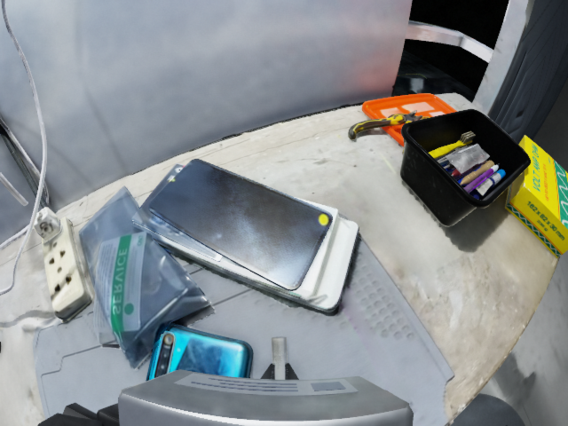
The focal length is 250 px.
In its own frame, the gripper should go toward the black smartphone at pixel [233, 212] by 0.038 m to the left and 0.108 m up.
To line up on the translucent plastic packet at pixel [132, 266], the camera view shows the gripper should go up.
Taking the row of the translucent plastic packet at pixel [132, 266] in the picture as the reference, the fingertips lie below it.
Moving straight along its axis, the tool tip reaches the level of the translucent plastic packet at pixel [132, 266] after 0.020 m.
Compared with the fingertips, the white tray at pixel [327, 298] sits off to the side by 0.035 m to the right.
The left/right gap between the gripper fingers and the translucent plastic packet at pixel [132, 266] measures 0.120 m to the left.
